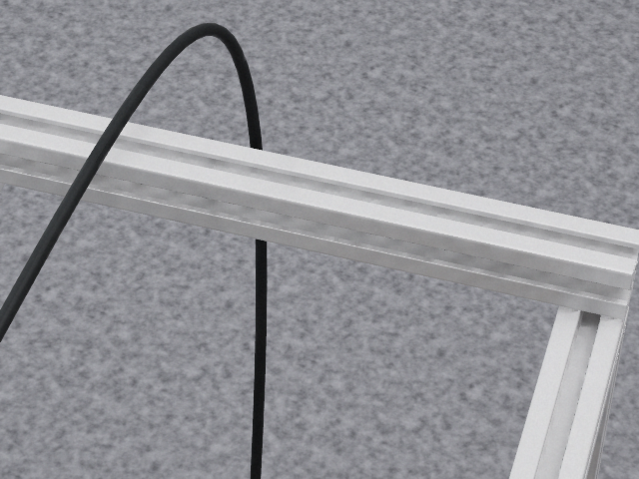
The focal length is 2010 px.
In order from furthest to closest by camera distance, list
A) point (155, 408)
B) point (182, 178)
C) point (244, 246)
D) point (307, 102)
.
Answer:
point (307, 102)
point (244, 246)
point (155, 408)
point (182, 178)

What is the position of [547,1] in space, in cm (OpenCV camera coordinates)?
(19.8, -20.6, 173.9)

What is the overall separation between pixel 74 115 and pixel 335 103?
1.01 metres

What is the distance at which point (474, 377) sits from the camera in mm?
1423

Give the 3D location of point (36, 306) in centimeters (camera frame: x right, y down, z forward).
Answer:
(-20.6, 4.9, 146.4)

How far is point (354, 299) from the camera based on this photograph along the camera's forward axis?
1476mm

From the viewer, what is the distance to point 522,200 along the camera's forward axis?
1557 mm

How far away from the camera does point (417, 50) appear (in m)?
1.69

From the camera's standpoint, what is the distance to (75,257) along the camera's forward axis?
1.50 m

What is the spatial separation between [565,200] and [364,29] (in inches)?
10.20

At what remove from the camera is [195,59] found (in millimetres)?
1673

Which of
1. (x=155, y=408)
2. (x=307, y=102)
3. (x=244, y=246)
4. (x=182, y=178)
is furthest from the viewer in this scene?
(x=307, y=102)

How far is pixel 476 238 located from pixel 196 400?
2.696ft

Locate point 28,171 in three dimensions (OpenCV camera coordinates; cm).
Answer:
(-9.2, -2.2, 63.6)

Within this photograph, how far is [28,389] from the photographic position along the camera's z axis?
1407 millimetres

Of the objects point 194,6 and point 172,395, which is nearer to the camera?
point 172,395

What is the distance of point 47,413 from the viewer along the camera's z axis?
54.77 inches

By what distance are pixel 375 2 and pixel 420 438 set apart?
49.1 cm

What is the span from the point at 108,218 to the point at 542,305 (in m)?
0.34

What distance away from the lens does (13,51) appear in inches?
65.96

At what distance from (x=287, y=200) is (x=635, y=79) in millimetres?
1097

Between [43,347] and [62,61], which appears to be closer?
[43,347]

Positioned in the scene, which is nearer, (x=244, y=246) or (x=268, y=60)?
(x=244, y=246)
